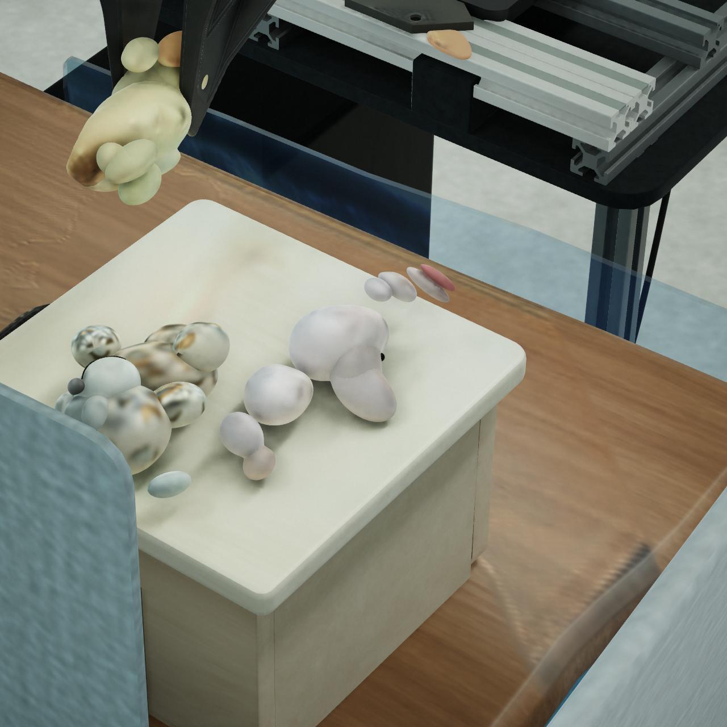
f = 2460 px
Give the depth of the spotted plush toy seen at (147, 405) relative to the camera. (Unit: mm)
~769 millimetres
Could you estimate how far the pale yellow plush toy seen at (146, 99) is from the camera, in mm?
~799 millimetres
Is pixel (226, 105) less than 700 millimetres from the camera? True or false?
false
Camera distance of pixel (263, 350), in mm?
~835 millimetres
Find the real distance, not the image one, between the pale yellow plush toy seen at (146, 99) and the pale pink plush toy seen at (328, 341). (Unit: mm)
~98 millimetres
